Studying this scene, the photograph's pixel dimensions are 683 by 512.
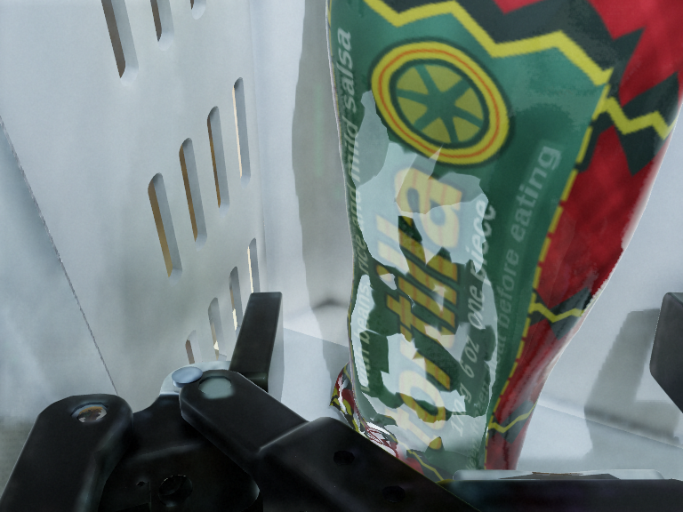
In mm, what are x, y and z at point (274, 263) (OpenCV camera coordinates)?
(-20, 2, 207)

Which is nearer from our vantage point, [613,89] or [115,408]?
[613,89]

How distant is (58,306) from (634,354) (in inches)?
5.83

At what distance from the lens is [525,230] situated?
3.97 inches

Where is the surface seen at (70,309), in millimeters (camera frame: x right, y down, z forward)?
(-45, 9, 112)

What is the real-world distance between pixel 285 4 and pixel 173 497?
0.098 metres

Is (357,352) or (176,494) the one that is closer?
(176,494)

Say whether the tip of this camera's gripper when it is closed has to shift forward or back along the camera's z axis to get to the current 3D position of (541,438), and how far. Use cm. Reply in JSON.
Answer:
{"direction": "forward", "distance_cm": 3.9}

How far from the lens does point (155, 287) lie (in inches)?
5.51

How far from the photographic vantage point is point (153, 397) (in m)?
0.156

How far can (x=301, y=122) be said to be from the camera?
168 millimetres

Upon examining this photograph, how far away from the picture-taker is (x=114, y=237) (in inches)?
4.69

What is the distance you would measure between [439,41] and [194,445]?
0.070 m

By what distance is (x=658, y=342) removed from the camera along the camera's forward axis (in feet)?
0.508

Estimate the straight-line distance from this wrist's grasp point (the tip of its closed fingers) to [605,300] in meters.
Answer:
0.039

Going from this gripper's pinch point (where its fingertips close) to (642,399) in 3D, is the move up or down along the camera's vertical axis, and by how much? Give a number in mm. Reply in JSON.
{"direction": "down", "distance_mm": 29}

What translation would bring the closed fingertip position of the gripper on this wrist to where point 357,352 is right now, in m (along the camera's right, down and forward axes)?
(-0.025, 0.011, 0.001)

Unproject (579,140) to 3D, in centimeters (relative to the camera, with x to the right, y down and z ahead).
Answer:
(3.1, -1.5, 8.8)

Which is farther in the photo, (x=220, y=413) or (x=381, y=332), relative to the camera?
(x=381, y=332)

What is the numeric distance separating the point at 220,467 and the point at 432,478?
85 mm

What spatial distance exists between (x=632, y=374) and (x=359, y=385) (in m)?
0.079

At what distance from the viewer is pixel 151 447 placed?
102 millimetres

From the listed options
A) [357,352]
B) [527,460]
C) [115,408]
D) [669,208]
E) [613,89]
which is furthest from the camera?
[527,460]

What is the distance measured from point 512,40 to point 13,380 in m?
0.087

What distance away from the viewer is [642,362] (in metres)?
0.187

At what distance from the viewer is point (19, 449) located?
0.113 m

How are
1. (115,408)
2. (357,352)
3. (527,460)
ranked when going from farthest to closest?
(527,460) > (357,352) > (115,408)
